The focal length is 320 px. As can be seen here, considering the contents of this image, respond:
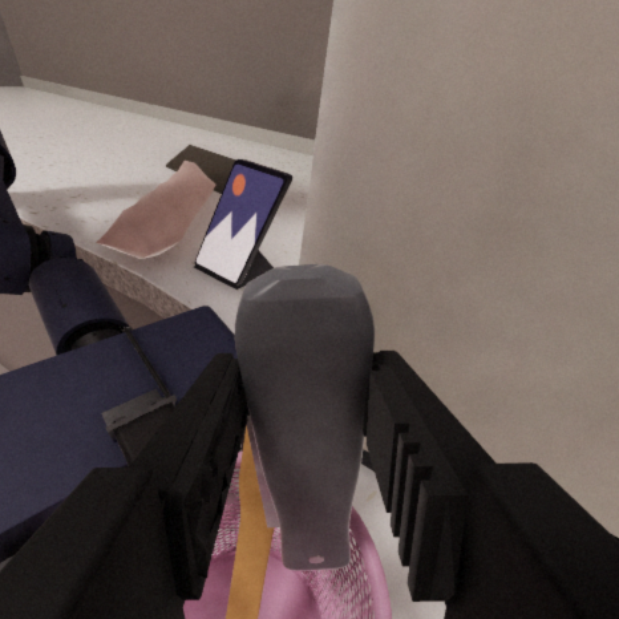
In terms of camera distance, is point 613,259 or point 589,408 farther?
point 589,408

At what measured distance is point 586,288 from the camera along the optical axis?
11.2 centimetres

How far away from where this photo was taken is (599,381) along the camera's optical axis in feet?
0.397

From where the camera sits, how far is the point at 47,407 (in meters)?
0.150

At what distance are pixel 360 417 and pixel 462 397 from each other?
10.9cm

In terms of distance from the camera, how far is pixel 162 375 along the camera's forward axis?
0.176 meters

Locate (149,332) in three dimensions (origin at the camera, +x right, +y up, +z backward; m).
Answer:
(-0.102, -0.016, -0.199)

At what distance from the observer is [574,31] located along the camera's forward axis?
91 mm

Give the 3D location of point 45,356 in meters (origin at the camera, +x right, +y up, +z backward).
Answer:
(-0.740, -0.139, -0.860)

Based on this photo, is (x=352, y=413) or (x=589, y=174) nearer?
(x=352, y=413)

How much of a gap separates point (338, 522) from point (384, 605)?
0.030 metres

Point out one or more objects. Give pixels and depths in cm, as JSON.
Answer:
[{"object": "pink slab", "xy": [172, 211], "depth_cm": 42.5}, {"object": "phone", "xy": [233, 266], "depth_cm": 36.5}, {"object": "grey utensil", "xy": [284, 351], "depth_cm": 5.5}]

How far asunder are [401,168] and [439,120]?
1.8 cm

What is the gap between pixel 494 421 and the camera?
149mm

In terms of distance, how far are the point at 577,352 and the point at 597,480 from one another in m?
0.064

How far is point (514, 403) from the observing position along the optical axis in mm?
141

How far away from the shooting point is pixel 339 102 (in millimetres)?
126
